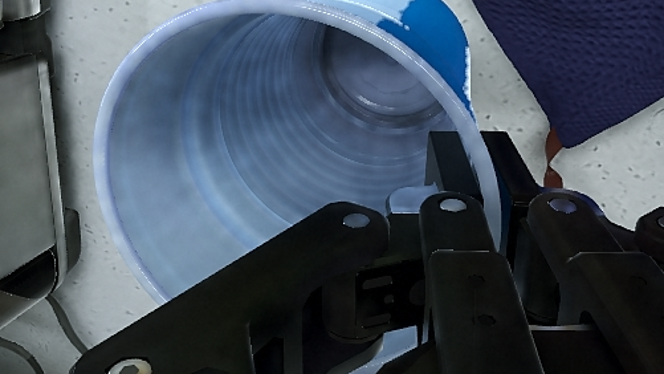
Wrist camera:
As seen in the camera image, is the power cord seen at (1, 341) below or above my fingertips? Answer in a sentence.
The power cord seen at (1, 341) appears below the fingertips in the camera image.

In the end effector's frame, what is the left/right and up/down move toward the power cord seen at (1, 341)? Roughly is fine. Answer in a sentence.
The offset is 27 cm left and 24 cm down.

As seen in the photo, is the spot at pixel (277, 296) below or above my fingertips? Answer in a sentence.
The spot at pixel (277, 296) appears below the fingertips in the photo.

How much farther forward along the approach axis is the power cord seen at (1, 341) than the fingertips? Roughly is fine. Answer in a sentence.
I'd say 24 cm.

